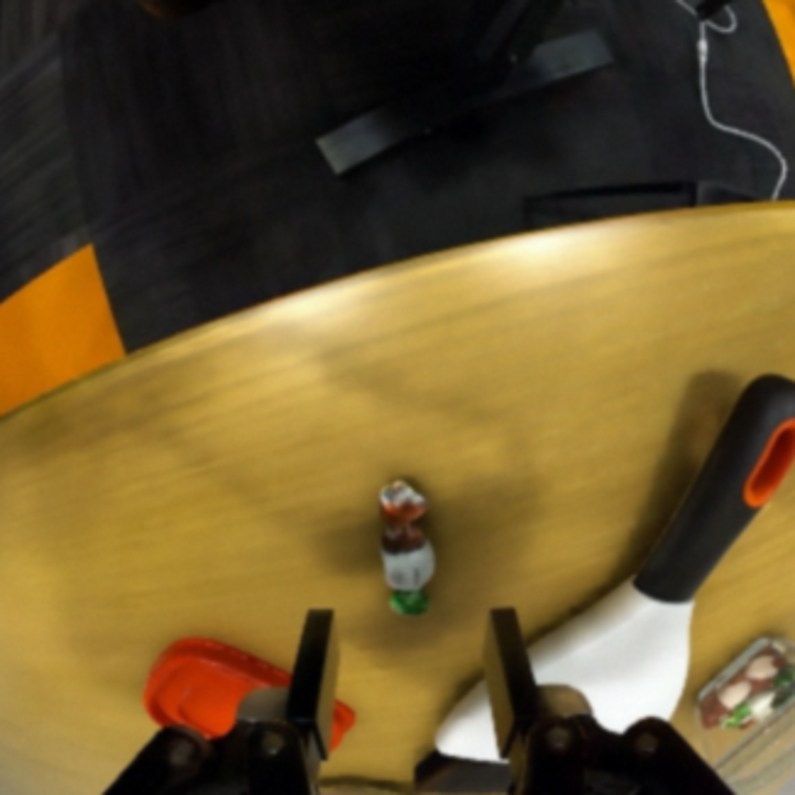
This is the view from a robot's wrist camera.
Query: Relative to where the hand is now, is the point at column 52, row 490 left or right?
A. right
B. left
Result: B. left
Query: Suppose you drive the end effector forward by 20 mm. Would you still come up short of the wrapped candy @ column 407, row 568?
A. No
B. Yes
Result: B. Yes
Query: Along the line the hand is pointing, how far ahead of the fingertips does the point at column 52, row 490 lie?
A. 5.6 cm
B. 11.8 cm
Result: A. 5.6 cm
